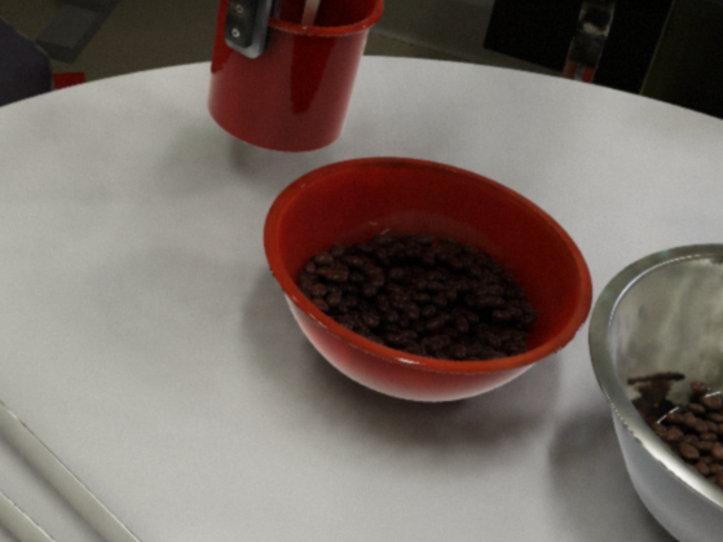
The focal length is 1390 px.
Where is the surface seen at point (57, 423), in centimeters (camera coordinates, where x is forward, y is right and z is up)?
(62.5, -13.7, -6.9)

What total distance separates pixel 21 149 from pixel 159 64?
1.50m

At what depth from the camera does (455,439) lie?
26.13 inches

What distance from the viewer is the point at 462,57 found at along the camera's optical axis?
2.43 meters

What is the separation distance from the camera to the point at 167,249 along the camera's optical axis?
73.4 centimetres

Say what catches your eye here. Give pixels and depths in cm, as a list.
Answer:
- red bowl (393, 205): 74.4 cm

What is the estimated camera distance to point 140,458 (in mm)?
618

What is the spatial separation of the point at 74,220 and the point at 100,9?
1604mm

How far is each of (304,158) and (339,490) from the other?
0.26m

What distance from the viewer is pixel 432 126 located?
0.87 metres

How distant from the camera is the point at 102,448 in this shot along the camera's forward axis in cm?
61.8

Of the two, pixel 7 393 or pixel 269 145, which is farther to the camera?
pixel 269 145

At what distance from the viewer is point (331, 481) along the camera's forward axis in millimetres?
628

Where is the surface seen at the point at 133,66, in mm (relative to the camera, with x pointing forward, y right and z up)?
(2224, -360, 322)

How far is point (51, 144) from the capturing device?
2.575ft

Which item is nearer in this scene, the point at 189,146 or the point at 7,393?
the point at 7,393

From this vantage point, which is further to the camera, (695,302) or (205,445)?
(695,302)

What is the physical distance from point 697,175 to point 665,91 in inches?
7.96
